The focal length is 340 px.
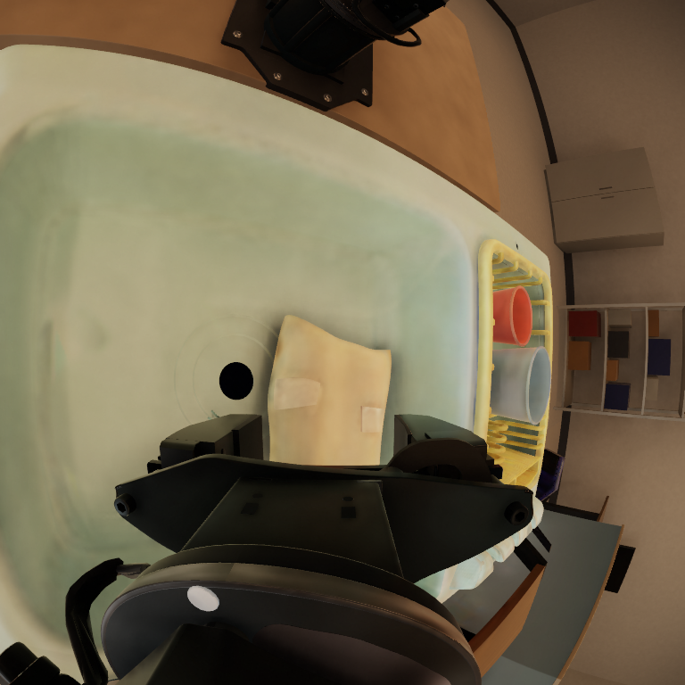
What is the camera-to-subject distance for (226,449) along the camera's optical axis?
89 mm

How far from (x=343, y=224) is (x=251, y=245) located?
0.05 metres

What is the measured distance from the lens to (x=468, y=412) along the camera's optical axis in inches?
6.87

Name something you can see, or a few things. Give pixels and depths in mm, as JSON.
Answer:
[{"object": "beige rectangular packet", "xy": [317, 378], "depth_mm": 157}, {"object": "yellow dish rack", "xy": [526, 467], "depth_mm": 228}]

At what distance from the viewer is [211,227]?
14.3 centimetres

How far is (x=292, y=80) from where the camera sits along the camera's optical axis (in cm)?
22.2

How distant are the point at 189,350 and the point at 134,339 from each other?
26 mm

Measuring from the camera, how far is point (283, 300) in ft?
0.55

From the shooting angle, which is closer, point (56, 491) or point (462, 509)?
point (462, 509)

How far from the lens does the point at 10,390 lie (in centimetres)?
7.1

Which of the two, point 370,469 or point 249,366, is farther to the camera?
point 249,366

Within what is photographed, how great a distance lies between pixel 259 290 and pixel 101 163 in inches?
3.69

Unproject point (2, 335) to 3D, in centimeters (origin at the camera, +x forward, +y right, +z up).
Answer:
(6.5, -10.2, 0.2)

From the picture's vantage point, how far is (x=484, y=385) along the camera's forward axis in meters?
0.17

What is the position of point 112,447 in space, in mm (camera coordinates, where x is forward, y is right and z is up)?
(116, -97, -44)

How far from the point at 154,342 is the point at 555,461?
0.50 meters

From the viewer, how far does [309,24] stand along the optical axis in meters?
0.17
